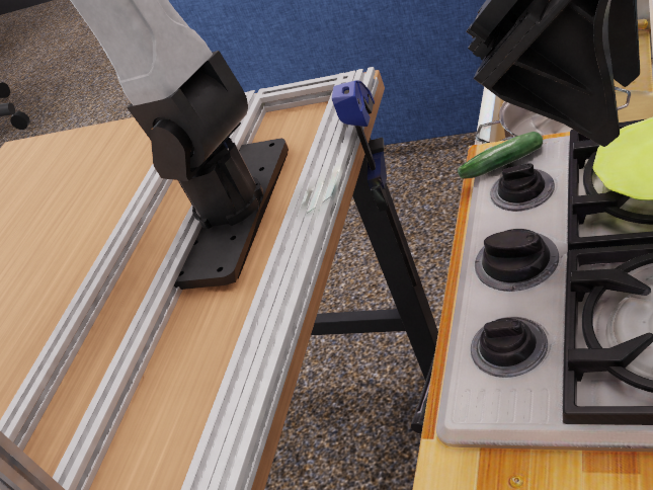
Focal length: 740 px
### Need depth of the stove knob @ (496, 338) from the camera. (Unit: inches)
18 inches.

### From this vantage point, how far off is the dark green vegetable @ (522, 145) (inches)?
24 inches.

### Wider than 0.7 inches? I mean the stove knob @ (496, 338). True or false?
True.

